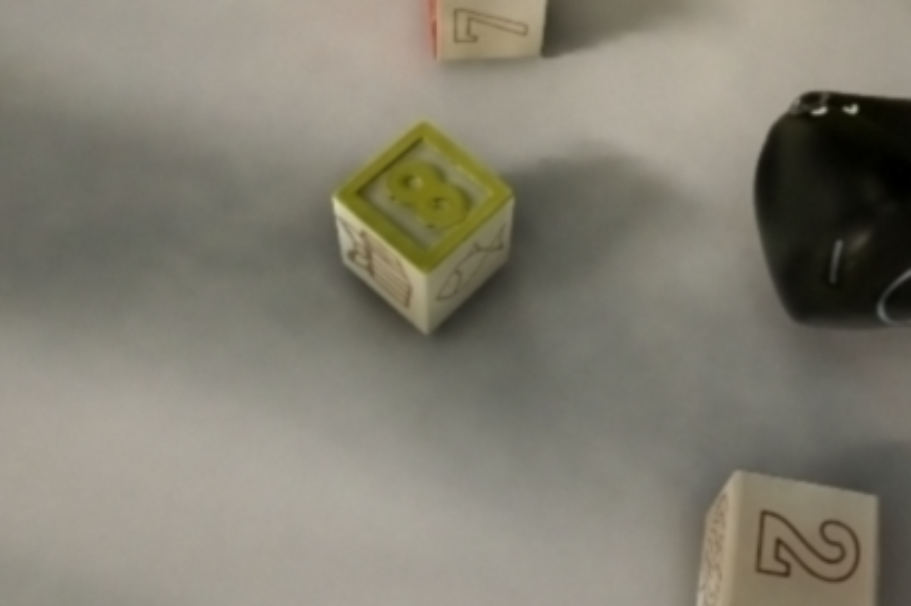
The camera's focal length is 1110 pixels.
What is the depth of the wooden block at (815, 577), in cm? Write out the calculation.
Actual size ≈ 3.7 cm
Opposite edges: (701, 565), (877, 584)
Apparent size = √((877 − 701)² + (584 − 565)²) = 177 px
Distance = focal length × actual size ÷ apparent size = 1110 × 3.7 ÷ 177 = 23.2 cm
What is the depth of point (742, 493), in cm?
22.1
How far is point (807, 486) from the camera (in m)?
0.22
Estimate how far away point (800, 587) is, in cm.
21.2
